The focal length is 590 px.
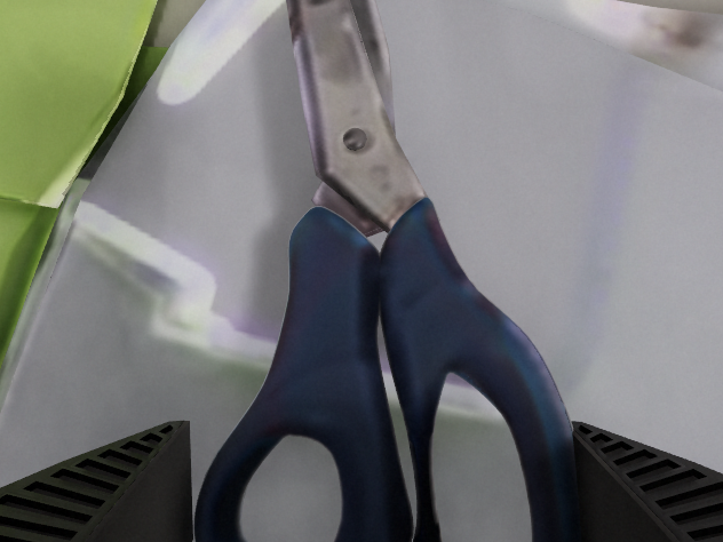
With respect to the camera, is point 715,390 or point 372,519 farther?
point 715,390

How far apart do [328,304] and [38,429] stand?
0.125 metres

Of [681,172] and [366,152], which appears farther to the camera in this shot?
[681,172]

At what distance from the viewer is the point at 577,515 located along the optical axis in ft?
0.379

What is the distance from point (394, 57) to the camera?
0.745ft

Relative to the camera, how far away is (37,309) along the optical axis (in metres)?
0.204

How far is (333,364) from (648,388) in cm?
13.0

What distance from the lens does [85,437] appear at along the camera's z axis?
0.191 meters

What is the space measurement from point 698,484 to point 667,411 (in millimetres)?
111

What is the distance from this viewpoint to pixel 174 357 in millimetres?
198

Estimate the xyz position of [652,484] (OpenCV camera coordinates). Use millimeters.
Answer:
(49, 36, 99)

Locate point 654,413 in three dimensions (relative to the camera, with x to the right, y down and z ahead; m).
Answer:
(0.099, 0.048, 0.198)

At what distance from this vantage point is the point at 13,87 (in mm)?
215

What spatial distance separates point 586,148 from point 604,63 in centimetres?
3.7

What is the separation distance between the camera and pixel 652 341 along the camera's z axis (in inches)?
7.99

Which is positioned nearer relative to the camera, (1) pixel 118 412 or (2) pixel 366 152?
(2) pixel 366 152

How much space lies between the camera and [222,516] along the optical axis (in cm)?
11.9
